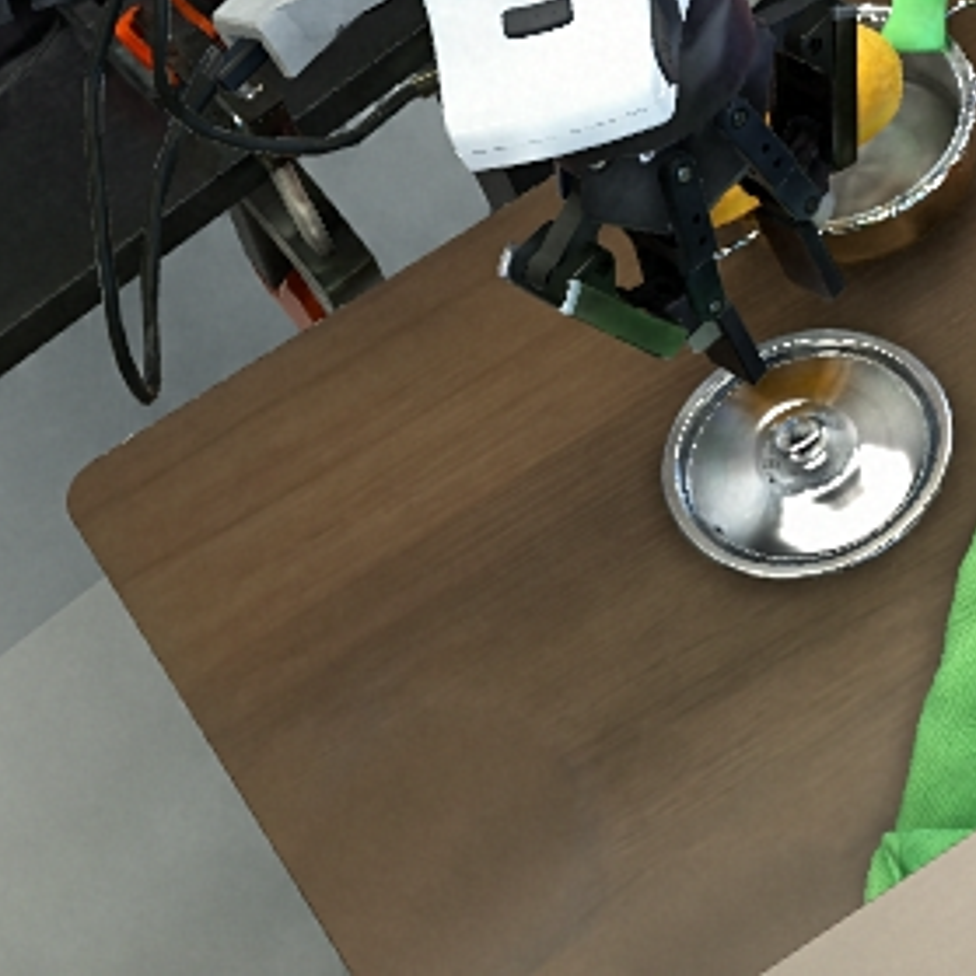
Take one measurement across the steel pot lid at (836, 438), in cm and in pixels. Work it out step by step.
True size ≈ 10.0 cm
Endpoints: (678, 531), (937, 380)
Apparent size = √((937 − 678)² + (531 − 380)²) = 300 px
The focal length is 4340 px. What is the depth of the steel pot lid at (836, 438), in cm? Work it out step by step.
Depth = focal length × true size / apparent size = 4340 × 10.0 / 300 = 144.7 cm
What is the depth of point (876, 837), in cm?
135.1
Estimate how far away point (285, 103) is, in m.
1.531
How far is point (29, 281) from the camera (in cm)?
156.1
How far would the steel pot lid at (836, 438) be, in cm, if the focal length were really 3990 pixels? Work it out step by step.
Depth = focal length × true size / apparent size = 3990 × 10.0 / 300 = 133.0 cm
